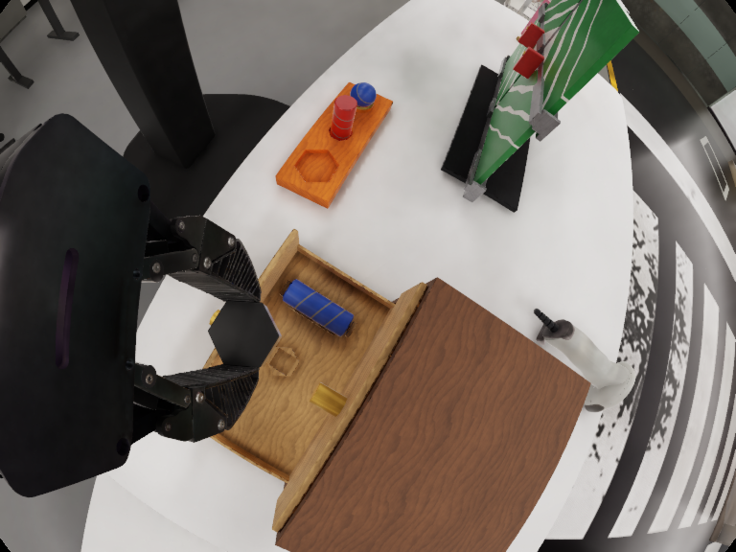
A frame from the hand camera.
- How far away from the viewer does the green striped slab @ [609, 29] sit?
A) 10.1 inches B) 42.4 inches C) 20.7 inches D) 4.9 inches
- D
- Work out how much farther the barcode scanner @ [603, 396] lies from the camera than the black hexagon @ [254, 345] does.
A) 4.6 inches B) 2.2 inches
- A
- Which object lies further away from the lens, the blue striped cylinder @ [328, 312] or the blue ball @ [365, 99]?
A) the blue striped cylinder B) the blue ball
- B
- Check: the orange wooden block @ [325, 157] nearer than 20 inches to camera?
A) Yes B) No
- A
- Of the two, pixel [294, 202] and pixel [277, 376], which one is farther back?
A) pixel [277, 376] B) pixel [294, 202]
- B
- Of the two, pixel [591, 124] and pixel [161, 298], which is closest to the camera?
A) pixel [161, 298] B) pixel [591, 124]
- A
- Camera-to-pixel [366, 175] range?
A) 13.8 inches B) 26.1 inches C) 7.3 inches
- A
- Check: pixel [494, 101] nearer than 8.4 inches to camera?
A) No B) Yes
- A
